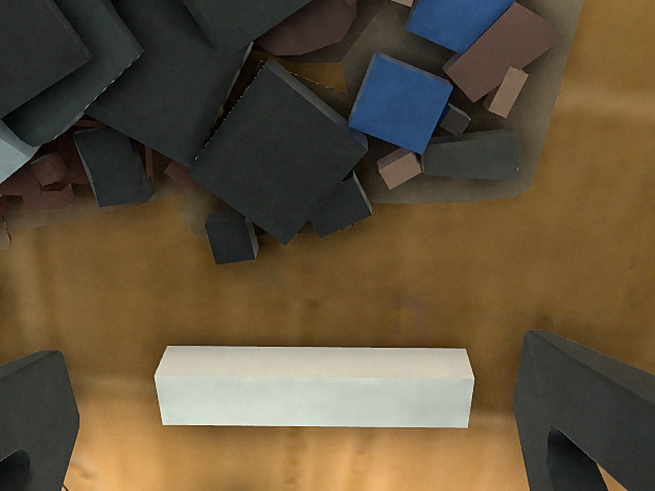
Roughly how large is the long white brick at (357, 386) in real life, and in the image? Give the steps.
Actual size ≈ 4.9 cm
Opposite edges: (155, 385), (473, 388)
Size in the image = √((473 − 155)² + (388 − 385)²) = 318 px
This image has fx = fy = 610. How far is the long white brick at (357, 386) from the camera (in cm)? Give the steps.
Distance = focal length × actual size / size in the image = 610 × 4.9 / 318 = 9.4 cm
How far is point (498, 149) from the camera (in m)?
0.079
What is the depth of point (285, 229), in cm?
8.2
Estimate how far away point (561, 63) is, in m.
0.078
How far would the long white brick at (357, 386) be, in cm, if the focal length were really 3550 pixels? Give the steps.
Distance = focal length × actual size / size in the image = 3550 × 4.9 / 318 = 54.7 cm
